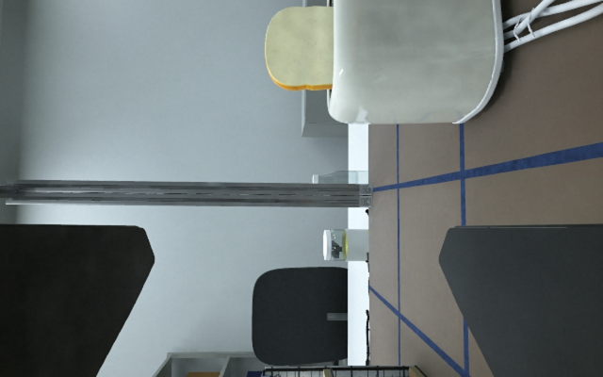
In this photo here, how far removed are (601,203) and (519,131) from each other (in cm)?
10.3

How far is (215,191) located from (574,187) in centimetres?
73.1

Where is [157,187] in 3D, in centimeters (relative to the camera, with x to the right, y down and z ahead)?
(-36.4, -0.4, 85.2)

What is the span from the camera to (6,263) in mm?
45

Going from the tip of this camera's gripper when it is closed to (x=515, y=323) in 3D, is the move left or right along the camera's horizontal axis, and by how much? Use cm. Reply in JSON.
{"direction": "right", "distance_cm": 3.8}

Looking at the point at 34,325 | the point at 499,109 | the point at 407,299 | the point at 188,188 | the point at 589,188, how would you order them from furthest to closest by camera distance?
the point at 188,188 → the point at 407,299 → the point at 499,109 → the point at 589,188 → the point at 34,325

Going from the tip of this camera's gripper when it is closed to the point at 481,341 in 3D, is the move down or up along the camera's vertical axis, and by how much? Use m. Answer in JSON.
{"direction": "down", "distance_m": 0.017}

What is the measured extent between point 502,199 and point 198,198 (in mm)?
689

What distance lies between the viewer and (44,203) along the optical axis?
830 millimetres

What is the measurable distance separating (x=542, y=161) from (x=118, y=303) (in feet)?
1.066

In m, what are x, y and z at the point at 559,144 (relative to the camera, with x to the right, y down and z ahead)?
(0.204, -0.035, 0.266)

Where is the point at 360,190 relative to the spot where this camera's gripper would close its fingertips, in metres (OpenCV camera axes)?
(0.152, -0.008, 0.777)

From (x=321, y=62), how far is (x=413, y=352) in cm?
48.4

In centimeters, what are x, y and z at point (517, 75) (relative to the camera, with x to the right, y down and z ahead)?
(20.3, -10.6, 31.5)

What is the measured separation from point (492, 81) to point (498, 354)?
0.329 m

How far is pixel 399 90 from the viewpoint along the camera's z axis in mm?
330

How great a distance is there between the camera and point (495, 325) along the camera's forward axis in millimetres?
63

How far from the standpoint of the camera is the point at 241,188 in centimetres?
86.1

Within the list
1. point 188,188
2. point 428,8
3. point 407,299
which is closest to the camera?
point 428,8

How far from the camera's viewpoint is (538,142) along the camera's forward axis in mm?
288

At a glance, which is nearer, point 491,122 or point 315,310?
point 491,122

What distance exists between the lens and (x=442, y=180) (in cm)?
46.5

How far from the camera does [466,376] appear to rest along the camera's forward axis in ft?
1.301

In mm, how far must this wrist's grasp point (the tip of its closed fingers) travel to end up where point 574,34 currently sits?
297

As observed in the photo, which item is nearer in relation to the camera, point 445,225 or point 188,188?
point 445,225

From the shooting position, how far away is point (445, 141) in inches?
18.07

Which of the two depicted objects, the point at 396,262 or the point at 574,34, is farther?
the point at 396,262
